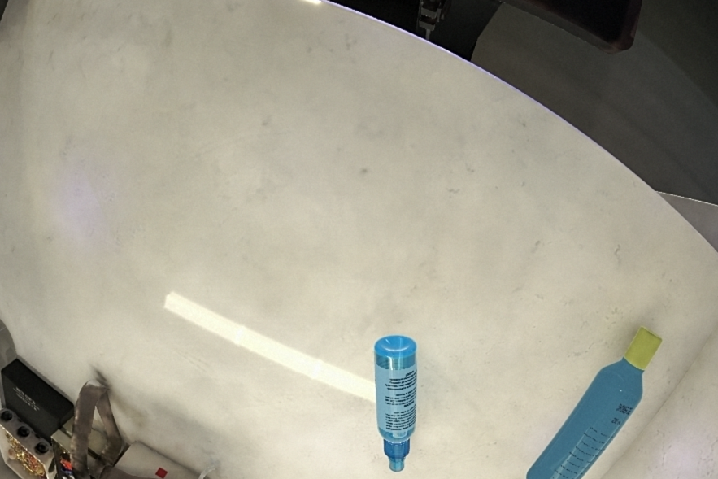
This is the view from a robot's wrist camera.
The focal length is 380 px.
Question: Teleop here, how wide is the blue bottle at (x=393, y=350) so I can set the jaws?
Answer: 30mm

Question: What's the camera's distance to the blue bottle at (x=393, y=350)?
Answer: 254mm

